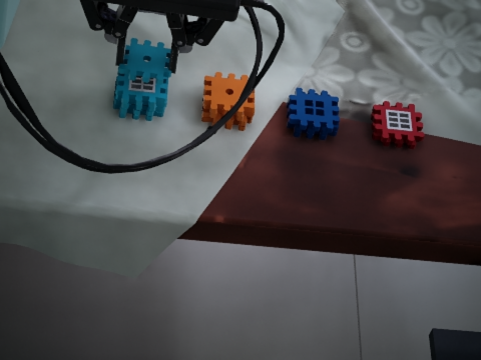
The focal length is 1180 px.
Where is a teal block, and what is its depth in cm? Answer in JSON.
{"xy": [159, 55], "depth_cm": 109.3}
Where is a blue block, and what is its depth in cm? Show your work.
Pixel: (305, 99)
Endpoints: (288, 107), (338, 112)
Size in the image = √((338 − 288)² + (112 − 107)²) = 50 px
Physical size ≈ 4.9 cm
Depth = focal length × physical size / size in the image = 1180 × 4.9 / 50 = 115.6 cm
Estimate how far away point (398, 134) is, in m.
1.130
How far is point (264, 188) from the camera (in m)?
1.083
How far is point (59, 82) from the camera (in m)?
1.126
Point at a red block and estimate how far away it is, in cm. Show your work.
Pixel: (406, 118)
Endpoints: (373, 120), (422, 125)
Size in the image = √((422 − 373)² + (125 − 120)²) = 49 px
Physical size ≈ 4.8 cm
Depth = focal length × physical size / size in the image = 1180 × 4.8 / 49 = 115.6 cm
